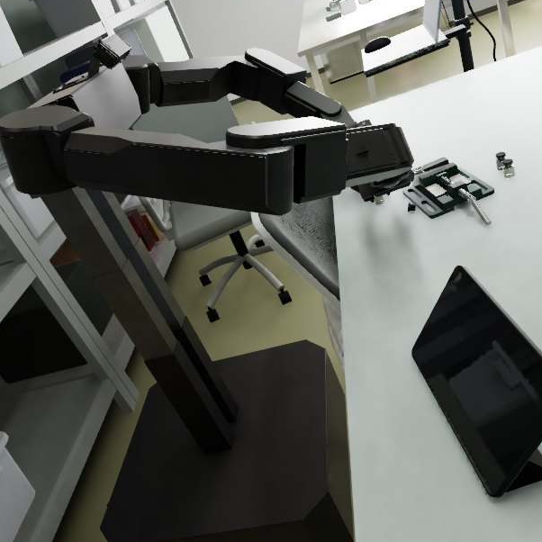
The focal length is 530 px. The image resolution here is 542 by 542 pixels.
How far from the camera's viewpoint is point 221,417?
55.43 inches

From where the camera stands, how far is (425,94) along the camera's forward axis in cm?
163.2

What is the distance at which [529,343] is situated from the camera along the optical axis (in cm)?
54.6

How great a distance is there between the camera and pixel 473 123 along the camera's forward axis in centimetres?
133.6

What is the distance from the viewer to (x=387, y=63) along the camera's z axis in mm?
1666

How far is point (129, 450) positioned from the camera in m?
1.559

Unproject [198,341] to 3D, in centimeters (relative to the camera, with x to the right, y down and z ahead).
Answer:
(-18.9, 18.4, 139.6)

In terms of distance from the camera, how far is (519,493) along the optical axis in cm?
55.3

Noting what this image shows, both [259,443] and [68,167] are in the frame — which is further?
[259,443]

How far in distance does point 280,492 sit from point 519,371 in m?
0.853

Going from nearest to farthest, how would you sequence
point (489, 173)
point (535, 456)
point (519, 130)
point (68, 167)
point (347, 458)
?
1. point (535, 456)
2. point (68, 167)
3. point (489, 173)
4. point (519, 130)
5. point (347, 458)

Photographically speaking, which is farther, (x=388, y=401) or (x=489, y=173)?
(x=489, y=173)

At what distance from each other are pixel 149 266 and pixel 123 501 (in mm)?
644

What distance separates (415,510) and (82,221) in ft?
2.657

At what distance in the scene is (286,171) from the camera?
69.0 cm

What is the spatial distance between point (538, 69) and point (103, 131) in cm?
125.5

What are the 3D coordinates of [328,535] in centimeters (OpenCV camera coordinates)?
(13.3, 61.4, 124.9)
